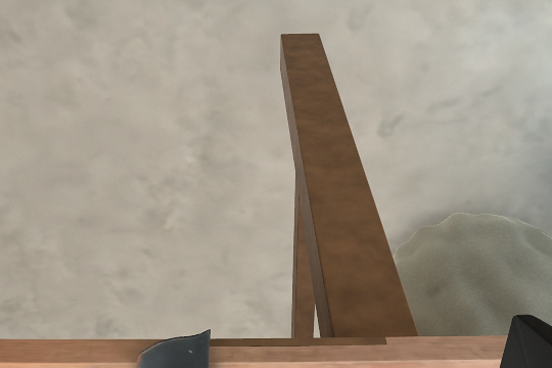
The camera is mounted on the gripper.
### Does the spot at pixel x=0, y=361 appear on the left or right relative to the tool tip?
I'm going with left.

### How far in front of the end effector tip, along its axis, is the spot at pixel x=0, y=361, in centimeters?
18.4 cm.

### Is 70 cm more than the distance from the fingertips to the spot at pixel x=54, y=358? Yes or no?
Yes.

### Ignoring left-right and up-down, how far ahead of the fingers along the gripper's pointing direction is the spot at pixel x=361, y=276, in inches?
About 12.5 in along the axis.

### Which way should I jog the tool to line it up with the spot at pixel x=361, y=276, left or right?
Should be right.

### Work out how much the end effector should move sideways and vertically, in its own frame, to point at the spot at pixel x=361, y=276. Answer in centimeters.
Move the gripper 9.3 cm right and 22.9 cm down.

